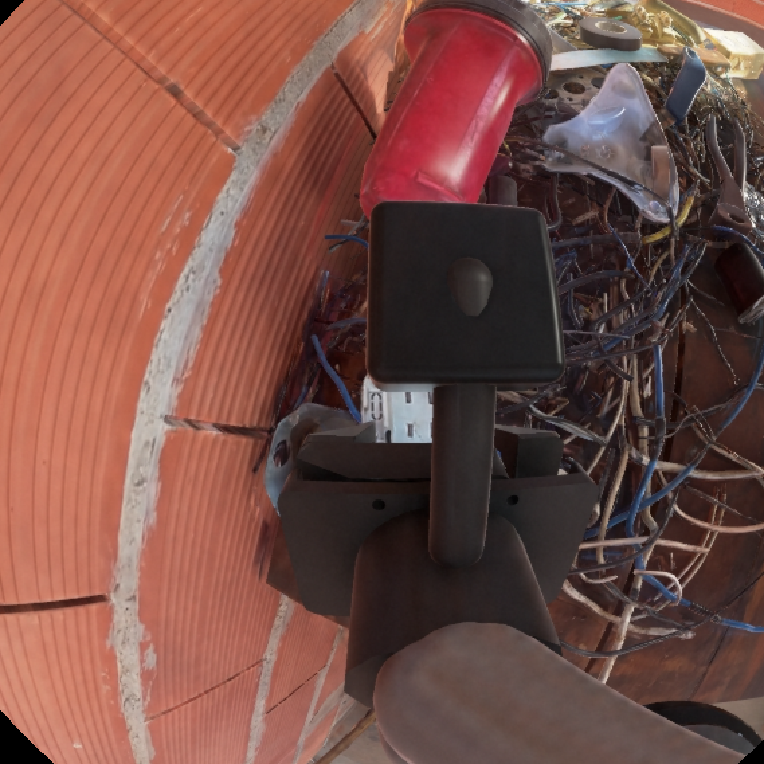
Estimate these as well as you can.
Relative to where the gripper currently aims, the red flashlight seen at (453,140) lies 19 millimeters right and 171 millimeters up.
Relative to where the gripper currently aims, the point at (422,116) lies 1 millimeter right and 186 millimeters up.
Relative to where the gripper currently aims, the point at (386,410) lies 21 millimeters left and 5 millimeters up.
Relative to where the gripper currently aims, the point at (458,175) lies 22 millimeters right and 148 millimeters up.
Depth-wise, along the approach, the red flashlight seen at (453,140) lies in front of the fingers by 34 millimeters.
